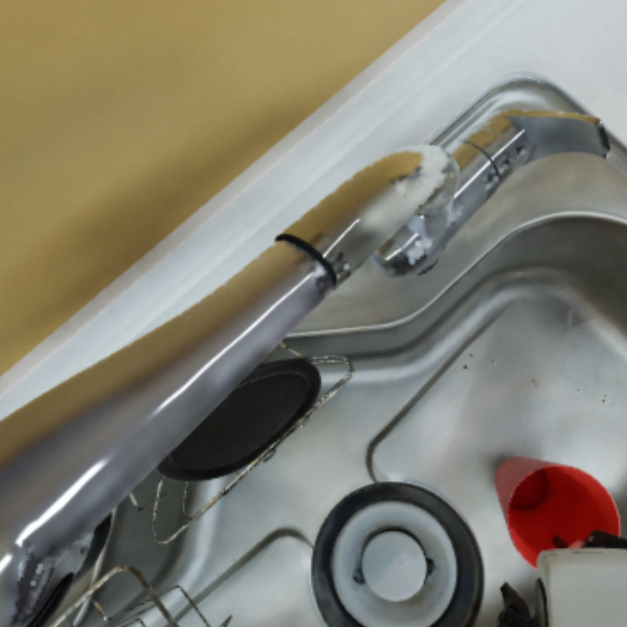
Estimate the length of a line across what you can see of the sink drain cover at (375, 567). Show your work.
True span ≈ 14.2 cm
Opposite edges: (331, 567), (455, 567)
Apparent span = 455 − 331 = 124 px
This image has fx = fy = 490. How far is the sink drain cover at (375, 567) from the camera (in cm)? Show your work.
Distance from the camera = focal length × true span ÷ apparent span = 490 × 14.2 ÷ 124 = 56.1 cm
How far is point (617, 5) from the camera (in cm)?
44.7
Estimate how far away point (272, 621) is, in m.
0.546
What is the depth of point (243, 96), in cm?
30.7
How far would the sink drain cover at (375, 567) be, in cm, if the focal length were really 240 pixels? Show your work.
Distance from the camera = focal length × true span ÷ apparent span = 240 × 14.2 ÷ 124 = 27.5 cm
